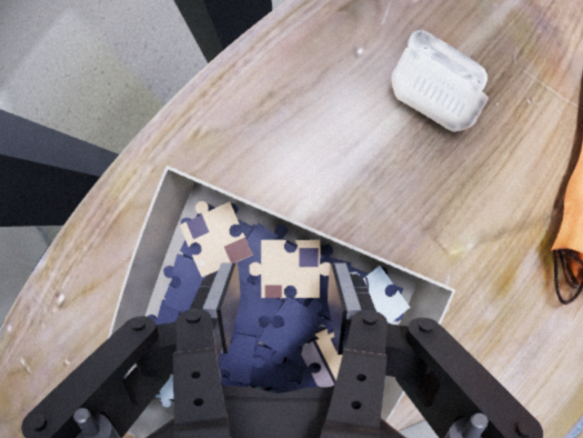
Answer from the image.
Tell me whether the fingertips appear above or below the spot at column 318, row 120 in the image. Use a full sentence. The fingertips appear below the spot at column 318, row 120 in the image.
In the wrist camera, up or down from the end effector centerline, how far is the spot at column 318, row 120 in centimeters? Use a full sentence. Viewed through the wrist-mounted camera, the spot at column 318, row 120 is displaced vertically from the gripper's boresight by 6 cm up.
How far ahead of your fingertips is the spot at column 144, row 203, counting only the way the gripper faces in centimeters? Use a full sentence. The gripper's remaining advance to be level with the spot at column 144, row 203 is 6 cm.
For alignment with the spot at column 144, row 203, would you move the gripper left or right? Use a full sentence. The spot at column 144, row 203 lies to the gripper's left.
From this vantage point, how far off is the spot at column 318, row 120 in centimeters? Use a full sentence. The camera sees the spot at column 318, row 120 at a depth of 20 cm.
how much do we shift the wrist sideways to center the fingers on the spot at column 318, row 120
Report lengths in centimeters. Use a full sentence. Seen from the wrist camera, the spot at column 318, row 120 is offset from the fingertips by 2 cm to the right.
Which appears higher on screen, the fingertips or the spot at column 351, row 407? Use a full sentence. The fingertips are higher in the 2D image.
